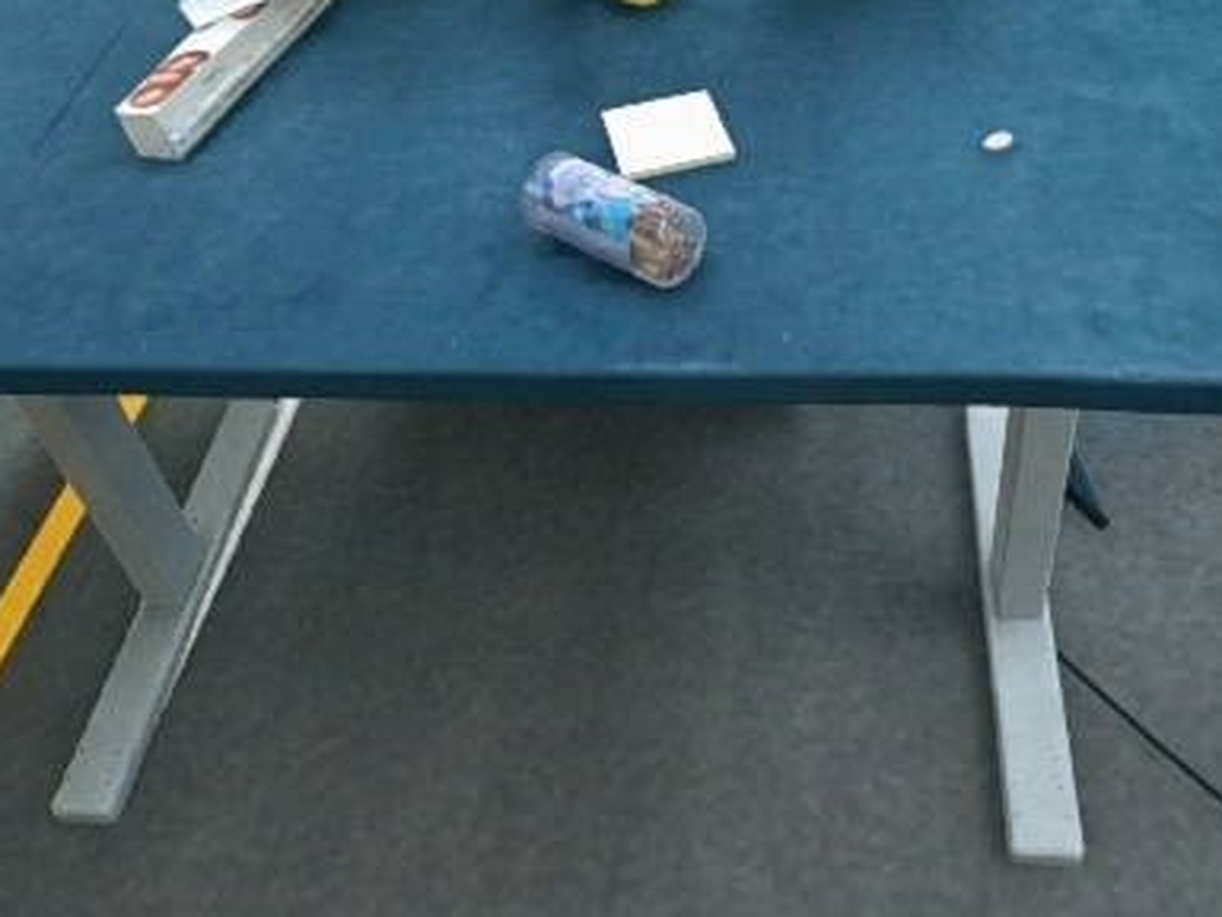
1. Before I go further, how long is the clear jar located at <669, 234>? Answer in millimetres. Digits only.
110
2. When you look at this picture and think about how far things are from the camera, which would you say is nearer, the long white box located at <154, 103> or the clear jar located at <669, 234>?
clear jar
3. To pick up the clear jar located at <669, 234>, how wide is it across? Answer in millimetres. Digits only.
51
